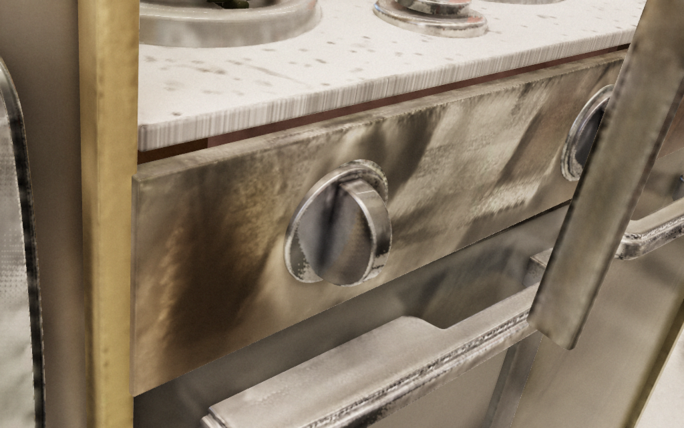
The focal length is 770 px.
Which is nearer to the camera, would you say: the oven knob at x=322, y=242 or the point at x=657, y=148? The point at x=657, y=148.
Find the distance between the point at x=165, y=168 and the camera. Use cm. About 22.6 cm.
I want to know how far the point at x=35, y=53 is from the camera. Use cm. About 19.5 cm.
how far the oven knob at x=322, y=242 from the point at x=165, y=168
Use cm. About 8.0 cm.
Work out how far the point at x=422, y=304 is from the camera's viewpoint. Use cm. About 38.5 cm.
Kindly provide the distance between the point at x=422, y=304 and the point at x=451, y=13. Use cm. About 14.0 cm.
